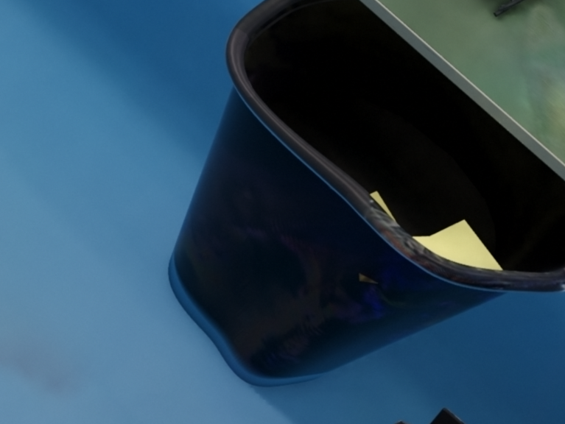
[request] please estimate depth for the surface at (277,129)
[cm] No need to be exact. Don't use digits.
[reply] Four hundred fifty centimetres
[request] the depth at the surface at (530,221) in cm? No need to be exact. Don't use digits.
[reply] Four hundred sixty-seven centimetres
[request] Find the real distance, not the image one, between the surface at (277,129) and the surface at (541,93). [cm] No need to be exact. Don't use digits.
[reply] Thirty-eight centimetres
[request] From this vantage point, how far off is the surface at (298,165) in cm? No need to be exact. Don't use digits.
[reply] Four hundred fifty-five centimetres
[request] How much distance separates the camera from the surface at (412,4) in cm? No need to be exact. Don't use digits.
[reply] Four hundred forty-one centimetres
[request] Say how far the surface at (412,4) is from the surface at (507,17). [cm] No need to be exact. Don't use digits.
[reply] Thirteen centimetres
